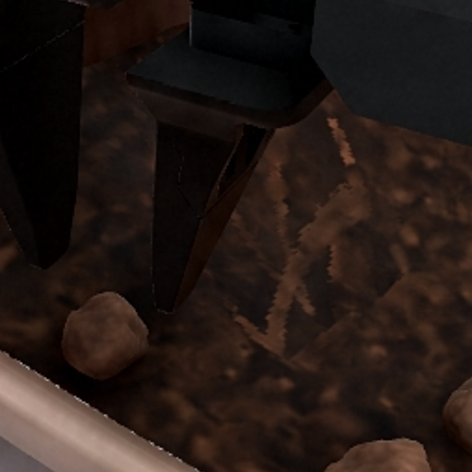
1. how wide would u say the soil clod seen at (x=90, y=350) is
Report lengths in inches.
The width of the soil clod seen at (x=90, y=350) is 0.8 inches.
